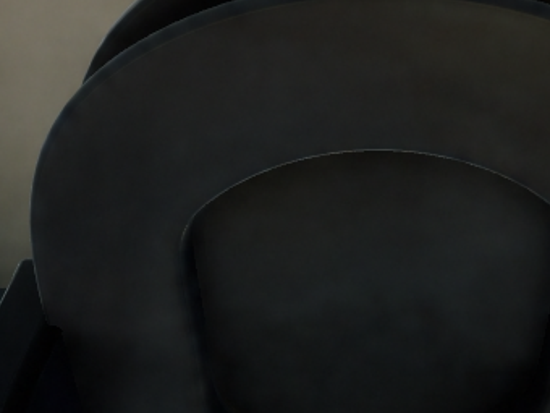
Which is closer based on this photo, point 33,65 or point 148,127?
point 148,127

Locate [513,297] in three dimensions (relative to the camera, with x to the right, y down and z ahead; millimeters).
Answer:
(20, 8, 72)

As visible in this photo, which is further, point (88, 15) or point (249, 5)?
point (88, 15)

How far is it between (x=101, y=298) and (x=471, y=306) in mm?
31

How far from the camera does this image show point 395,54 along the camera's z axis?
0.054m

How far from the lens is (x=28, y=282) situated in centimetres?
7.6

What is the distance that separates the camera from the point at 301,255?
0.232ft

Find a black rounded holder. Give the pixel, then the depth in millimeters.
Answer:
(261, 290), 74 millimeters

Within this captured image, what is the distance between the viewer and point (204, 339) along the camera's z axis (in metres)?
0.077

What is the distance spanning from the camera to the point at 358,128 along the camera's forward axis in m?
0.058

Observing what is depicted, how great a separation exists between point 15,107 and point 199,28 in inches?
6.83

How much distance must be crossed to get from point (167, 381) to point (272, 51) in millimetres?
34

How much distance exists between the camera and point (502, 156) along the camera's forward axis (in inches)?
2.31

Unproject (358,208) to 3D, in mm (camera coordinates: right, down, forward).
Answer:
(7, 0, 67)

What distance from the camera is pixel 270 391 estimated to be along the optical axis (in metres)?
0.081

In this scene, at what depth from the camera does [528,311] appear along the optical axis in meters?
0.073

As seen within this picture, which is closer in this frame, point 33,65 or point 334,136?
point 334,136
